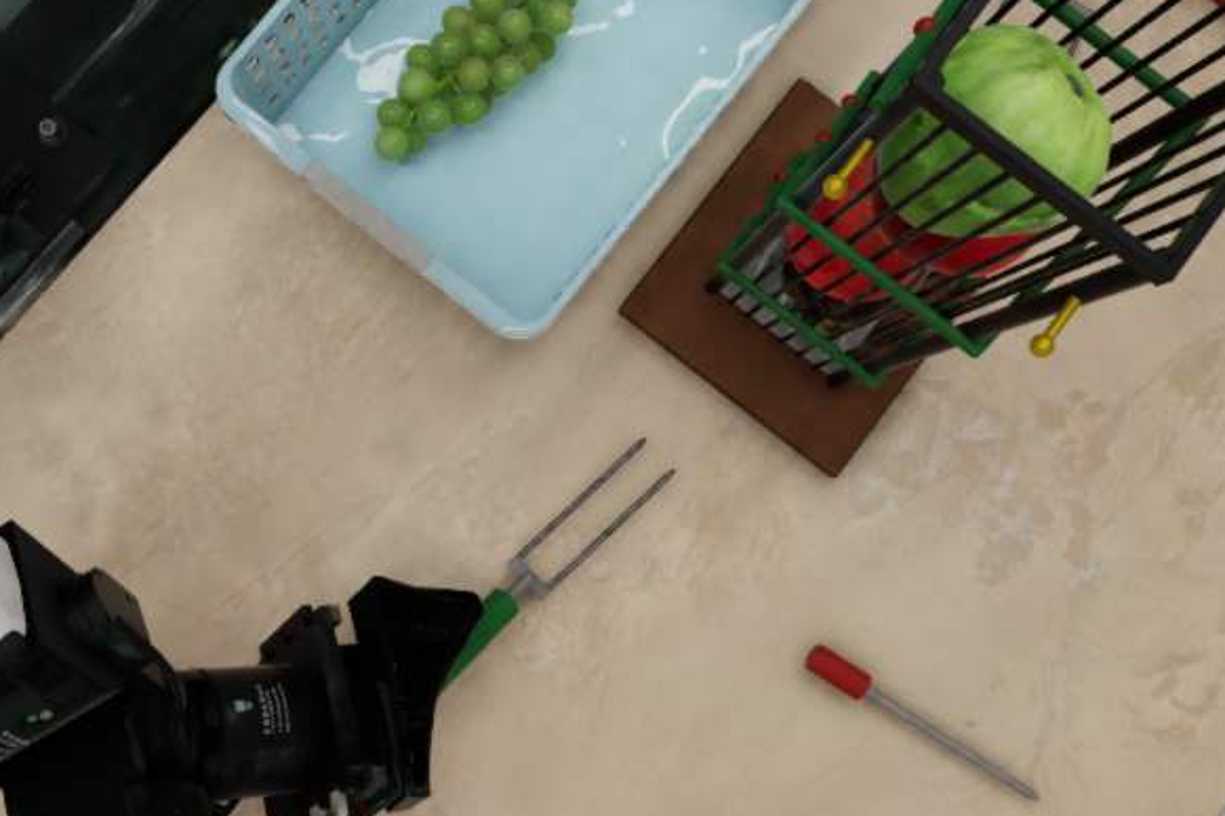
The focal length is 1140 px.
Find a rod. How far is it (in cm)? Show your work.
Position in the image: (853, 686)
Edge pixels: (808, 653), (1039, 800)
Size in the image = sqrt((1039 - 808)**2 + (800 - 653)**2) = 274 px
Actual size ~ 15.5 cm
Depth = focal length * actual size / size in the image = 1140 * 15.5 / 274 = 64.5 cm
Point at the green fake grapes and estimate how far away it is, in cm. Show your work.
Position in the image: (483, 64)
Edge pixels: (444, 11), (517, 84)
Size in the image = sqrt((517 - 444)**2 + (84 - 11)**2) = 103 px
Actual size ~ 5.7 cm
Depth = focal length * actual size / size in the image = 1140 * 5.7 / 103 = 63.1 cm
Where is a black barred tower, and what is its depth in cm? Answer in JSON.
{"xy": [809, 409], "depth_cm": 64.3}
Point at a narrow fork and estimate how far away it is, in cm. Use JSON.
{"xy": [504, 608], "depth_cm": 61.1}
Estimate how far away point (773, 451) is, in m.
0.65
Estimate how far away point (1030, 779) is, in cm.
64.2
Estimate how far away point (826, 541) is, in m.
0.65
